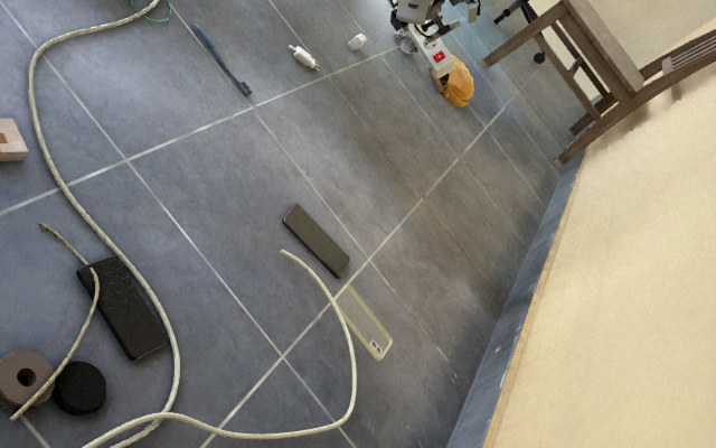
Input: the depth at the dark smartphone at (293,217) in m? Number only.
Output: 1.36
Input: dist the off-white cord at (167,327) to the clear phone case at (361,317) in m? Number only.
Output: 0.46
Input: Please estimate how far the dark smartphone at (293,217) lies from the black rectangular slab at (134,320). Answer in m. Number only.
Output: 0.47
